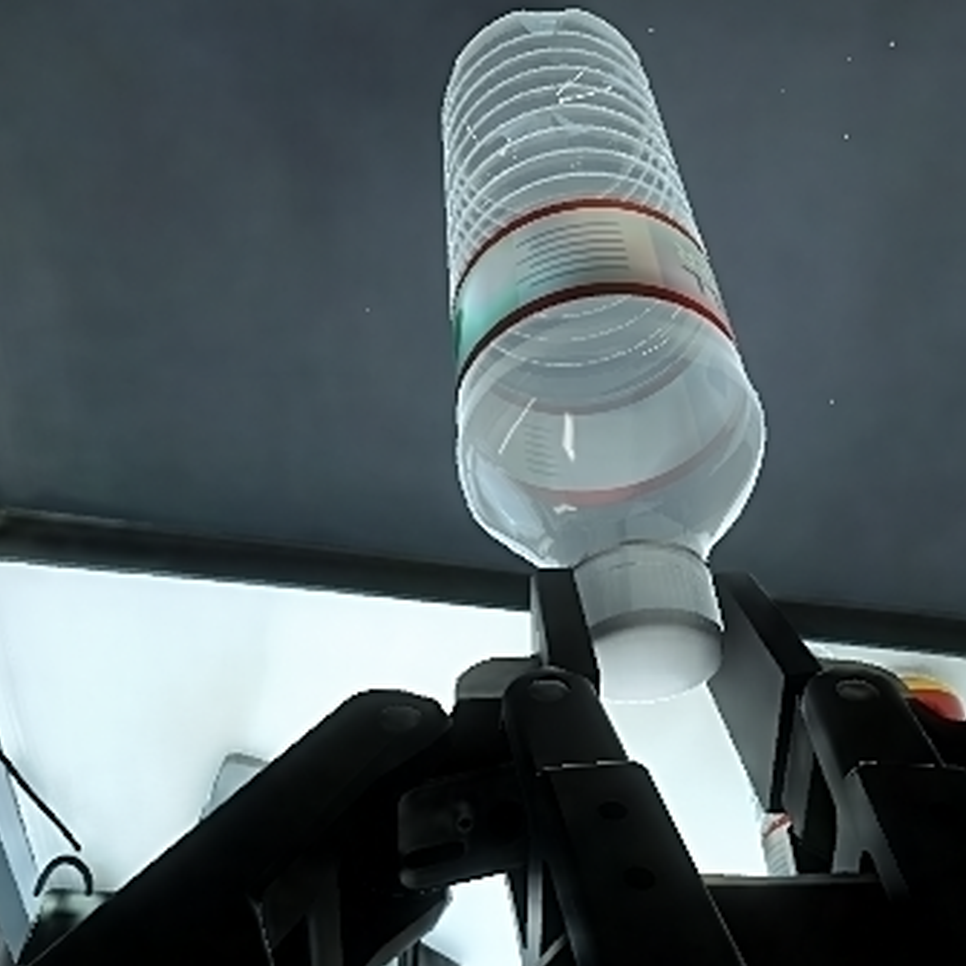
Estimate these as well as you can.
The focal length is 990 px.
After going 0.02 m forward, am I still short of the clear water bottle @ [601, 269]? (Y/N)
Y

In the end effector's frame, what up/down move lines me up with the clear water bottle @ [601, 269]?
up by 0.055 m

